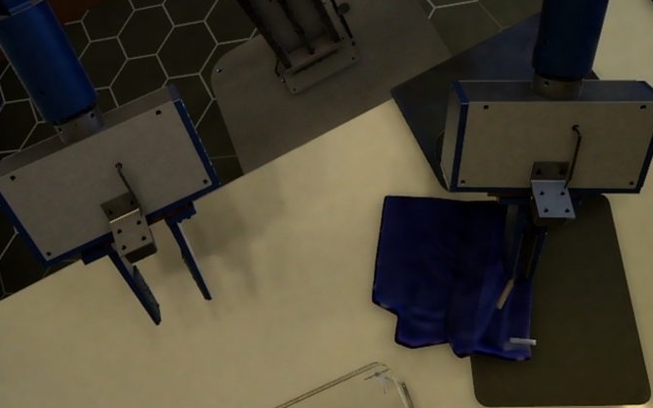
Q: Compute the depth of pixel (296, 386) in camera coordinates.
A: 26.2 in.
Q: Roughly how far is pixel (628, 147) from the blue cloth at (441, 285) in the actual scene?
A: 8.9 in.
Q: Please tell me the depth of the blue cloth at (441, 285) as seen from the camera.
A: 25.1 in.
